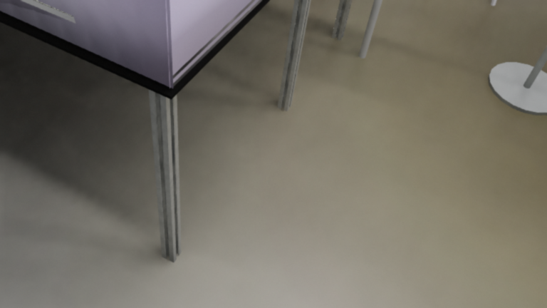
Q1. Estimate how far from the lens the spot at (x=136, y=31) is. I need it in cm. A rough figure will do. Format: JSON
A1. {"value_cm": 91}

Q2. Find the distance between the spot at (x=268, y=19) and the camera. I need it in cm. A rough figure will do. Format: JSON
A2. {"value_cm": 230}

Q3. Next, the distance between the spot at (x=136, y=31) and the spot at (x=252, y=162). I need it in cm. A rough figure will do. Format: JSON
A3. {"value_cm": 91}

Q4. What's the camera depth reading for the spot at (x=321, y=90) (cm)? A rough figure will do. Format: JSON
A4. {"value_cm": 205}

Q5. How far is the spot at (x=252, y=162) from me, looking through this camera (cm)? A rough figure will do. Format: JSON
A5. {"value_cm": 178}

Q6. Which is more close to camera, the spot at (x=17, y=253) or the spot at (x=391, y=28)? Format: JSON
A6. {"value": "spot at (x=17, y=253)"}

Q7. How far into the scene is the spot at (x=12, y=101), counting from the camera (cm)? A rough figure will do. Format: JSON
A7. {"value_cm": 183}

